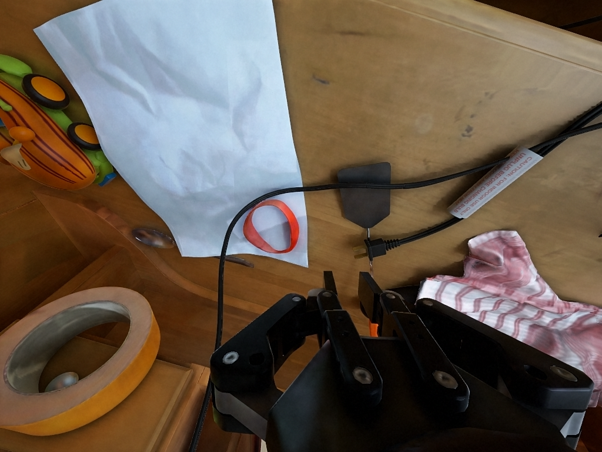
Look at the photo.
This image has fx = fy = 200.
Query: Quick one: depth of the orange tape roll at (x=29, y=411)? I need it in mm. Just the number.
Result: 152
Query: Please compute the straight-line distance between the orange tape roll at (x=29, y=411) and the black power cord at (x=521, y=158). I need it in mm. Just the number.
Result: 428
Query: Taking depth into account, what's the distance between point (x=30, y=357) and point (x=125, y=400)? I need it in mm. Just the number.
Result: 96
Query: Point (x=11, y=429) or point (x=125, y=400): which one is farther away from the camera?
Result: point (x=125, y=400)
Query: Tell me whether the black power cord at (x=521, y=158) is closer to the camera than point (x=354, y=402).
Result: no
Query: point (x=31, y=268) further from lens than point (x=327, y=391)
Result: yes
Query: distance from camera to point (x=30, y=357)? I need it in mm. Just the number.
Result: 190
